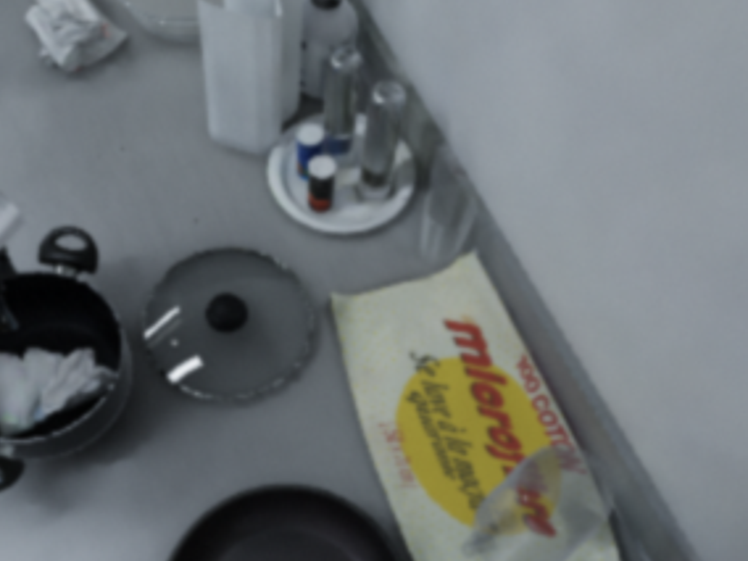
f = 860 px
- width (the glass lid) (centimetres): 25
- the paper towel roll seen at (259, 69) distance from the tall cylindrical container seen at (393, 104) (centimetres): 20
